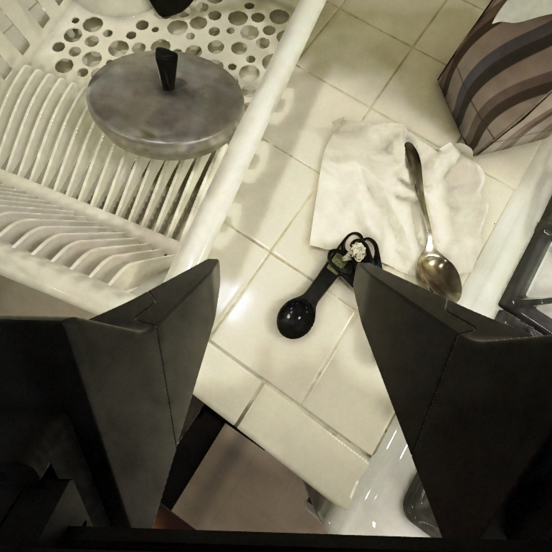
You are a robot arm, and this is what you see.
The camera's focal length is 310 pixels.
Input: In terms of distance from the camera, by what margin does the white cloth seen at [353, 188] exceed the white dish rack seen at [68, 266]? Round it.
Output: The white cloth seen at [353, 188] is 12 cm farther back.
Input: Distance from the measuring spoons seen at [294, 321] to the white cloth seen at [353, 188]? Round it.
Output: About 16 cm, straight-line.
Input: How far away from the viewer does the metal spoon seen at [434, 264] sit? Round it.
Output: 34 cm from the camera.
